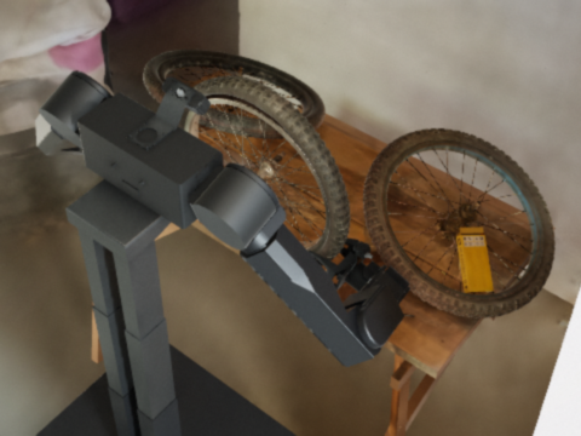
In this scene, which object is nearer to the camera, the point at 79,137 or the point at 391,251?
the point at 79,137

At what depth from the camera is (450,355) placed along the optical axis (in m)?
2.170

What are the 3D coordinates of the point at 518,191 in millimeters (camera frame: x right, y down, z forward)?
(564, -64, 2414)

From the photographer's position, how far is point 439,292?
2.174m

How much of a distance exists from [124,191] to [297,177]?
791mm

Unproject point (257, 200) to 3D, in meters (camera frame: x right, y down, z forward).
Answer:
(-0.057, -0.030, 1.670)

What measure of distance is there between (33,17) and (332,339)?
1660mm

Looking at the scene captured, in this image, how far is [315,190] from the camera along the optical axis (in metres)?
2.501

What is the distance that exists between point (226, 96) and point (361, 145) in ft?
2.118

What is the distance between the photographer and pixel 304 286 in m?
1.750

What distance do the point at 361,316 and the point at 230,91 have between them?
0.561m

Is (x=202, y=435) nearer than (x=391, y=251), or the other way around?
(x=391, y=251)

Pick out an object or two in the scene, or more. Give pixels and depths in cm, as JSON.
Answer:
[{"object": "blue rim wheel", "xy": [414, 141], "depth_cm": 235.9}, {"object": "bicycle wheel", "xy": [301, 92], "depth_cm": 272.8}, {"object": "small yellow box", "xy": [470, 237], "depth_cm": 224.8}, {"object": "silver wheel", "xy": [271, 170], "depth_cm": 218.7}, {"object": "knobby tire", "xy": [291, 116], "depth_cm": 197.6}]

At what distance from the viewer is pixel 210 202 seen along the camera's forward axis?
1.659m

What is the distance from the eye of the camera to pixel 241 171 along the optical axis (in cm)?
168.1

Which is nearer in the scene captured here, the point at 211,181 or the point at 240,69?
the point at 211,181

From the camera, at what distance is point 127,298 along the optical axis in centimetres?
187.3

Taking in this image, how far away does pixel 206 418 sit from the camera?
2.584 m
